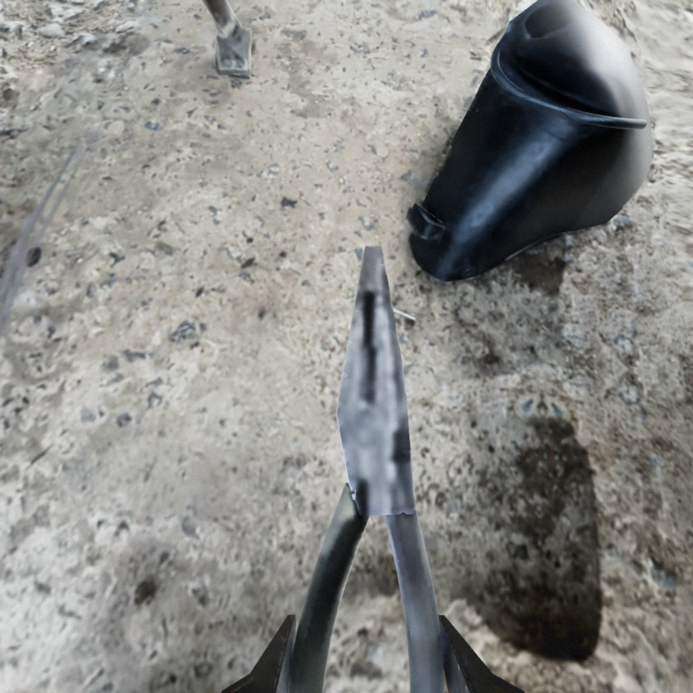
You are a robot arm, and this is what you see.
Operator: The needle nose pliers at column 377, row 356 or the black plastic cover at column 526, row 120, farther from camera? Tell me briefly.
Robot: That would be the black plastic cover.
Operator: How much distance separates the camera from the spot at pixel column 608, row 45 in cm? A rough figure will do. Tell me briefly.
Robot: I'd estimate 35cm.
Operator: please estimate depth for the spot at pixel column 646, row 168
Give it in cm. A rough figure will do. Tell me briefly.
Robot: I'd say 41cm.
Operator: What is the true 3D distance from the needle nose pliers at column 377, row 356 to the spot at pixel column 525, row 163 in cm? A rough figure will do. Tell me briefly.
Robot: They're about 25cm apart.
